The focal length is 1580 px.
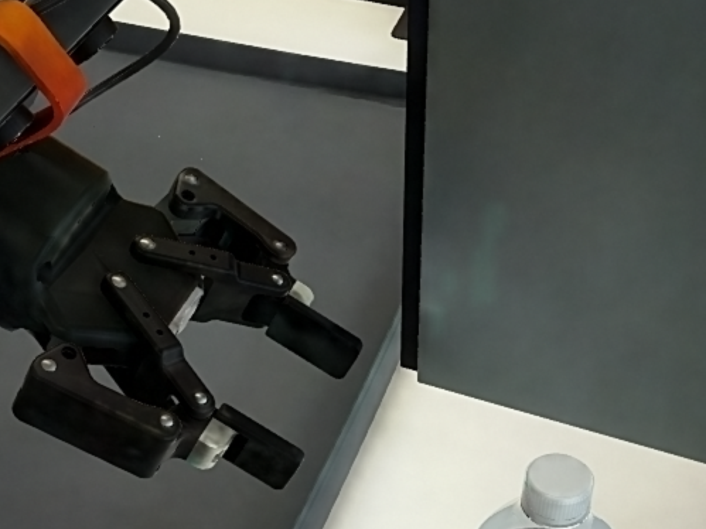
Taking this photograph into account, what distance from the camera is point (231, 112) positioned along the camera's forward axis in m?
1.155

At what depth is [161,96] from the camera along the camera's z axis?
3.835 ft

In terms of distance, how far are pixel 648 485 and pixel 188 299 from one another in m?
0.357

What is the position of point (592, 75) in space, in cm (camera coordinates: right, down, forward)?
(9.7, -7.7, 64.1)

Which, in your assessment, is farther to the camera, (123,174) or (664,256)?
(123,174)

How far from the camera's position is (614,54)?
0.631 m

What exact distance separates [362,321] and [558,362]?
0.820 feet

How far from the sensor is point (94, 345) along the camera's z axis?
0.594 meters

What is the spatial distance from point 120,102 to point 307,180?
0.168 m

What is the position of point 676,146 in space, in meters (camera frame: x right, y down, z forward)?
(0.132, -0.048, 0.645)

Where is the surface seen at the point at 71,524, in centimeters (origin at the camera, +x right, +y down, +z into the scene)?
(-15.0, 13.9, 83.8)

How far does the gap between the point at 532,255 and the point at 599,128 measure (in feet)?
0.257

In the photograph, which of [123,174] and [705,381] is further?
[123,174]

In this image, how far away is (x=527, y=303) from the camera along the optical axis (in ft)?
2.385

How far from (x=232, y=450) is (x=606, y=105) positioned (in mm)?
207

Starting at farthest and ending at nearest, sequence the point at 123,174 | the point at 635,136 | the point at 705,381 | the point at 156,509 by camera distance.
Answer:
the point at 123,174
the point at 156,509
the point at 705,381
the point at 635,136

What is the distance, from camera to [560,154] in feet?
2.199

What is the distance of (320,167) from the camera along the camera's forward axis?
3.616 feet

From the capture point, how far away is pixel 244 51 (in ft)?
3.906

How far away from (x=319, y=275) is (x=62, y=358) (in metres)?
0.444

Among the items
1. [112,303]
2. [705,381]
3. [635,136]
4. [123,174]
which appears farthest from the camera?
[123,174]

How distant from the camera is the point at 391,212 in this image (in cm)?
106.2
